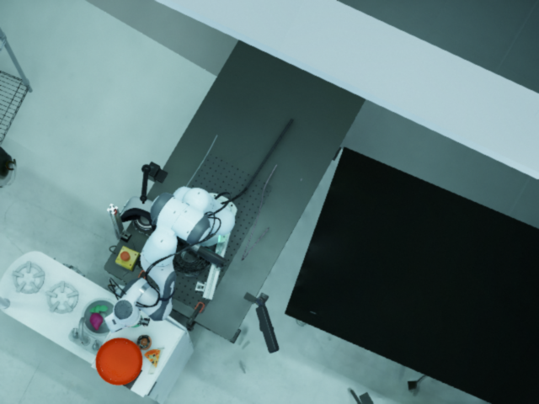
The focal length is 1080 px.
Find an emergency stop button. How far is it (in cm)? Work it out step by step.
Location: (125, 254)
Edges: (117, 253), (138, 263)
Apparent span = √((138 - 117)² + (263 - 253)²) = 23 px
Physical span ≈ 9.2 cm
Distance from the camera = focal length · physical span / apparent span = 1080 · 9.2 / 23 = 432.0 cm
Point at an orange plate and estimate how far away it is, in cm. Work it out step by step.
Location: (112, 359)
Edges: (118, 337), (118, 385)
Apparent span = 385 - 337 = 48 px
Physical span ≈ 18.3 cm
Distance from the camera = focal length · physical span / apparent span = 1080 · 18.3 / 48 = 411.8 cm
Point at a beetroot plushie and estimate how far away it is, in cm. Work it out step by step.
Location: (98, 318)
Edges: (92, 325), (100, 305)
Apparent span = √((100 - 92)² + (325 - 305)²) = 22 px
Physical span ≈ 9.4 cm
Distance from the camera = focal length · physical span / apparent span = 1080 · 9.4 / 22 = 461.5 cm
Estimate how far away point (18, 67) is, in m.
4.960
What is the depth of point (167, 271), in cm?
376.5
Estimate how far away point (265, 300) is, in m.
4.141
